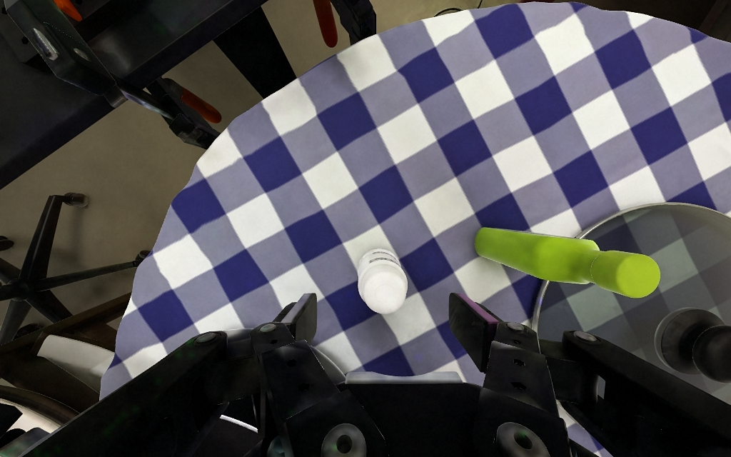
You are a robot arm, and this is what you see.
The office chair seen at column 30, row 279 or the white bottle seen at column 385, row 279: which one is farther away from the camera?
the office chair
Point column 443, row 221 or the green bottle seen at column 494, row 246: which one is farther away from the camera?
point column 443, row 221
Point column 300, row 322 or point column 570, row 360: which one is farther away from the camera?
point column 300, row 322
